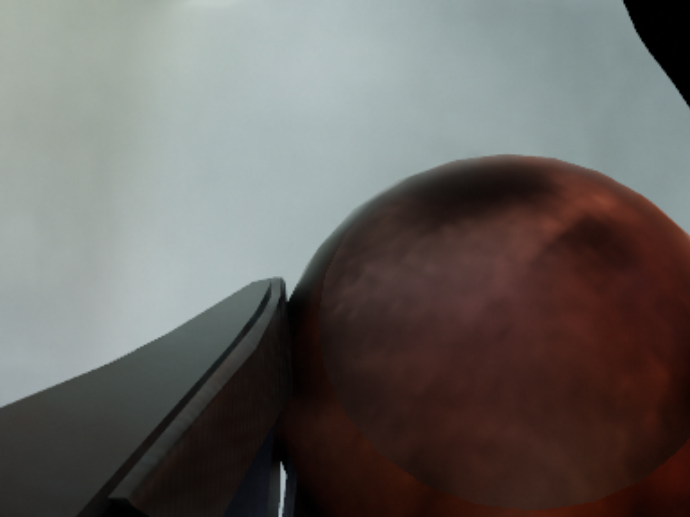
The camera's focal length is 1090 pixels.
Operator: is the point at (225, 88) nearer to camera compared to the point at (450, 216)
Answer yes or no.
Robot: No.
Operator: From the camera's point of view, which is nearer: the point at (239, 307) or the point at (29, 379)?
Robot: point at (239, 307)
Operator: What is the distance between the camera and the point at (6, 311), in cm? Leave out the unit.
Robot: 22.1
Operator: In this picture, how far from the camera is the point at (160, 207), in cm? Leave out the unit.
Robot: 22.7
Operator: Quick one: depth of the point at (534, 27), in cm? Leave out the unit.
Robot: 20.3
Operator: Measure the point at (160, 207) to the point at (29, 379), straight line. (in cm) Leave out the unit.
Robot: 4.3
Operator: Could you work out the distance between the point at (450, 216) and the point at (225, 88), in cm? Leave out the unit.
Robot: 13.4
